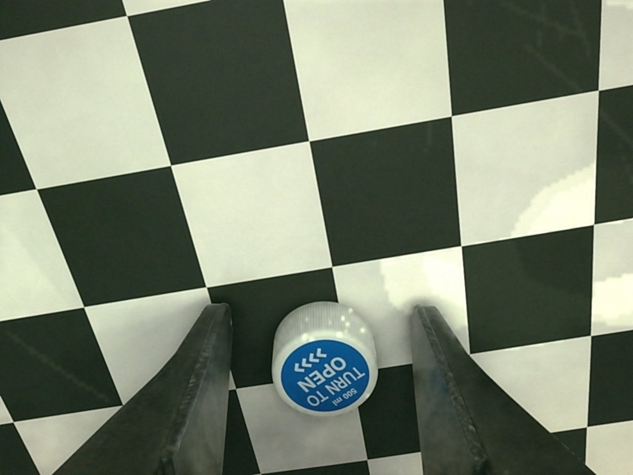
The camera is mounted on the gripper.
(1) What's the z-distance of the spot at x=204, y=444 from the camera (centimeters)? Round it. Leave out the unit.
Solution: 13
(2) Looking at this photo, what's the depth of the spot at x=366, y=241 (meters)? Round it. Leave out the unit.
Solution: 0.15
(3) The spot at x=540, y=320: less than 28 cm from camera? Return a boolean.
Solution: True
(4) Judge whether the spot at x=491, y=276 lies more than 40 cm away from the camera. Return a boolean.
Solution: False
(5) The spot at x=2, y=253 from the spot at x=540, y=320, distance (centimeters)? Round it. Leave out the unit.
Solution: 16
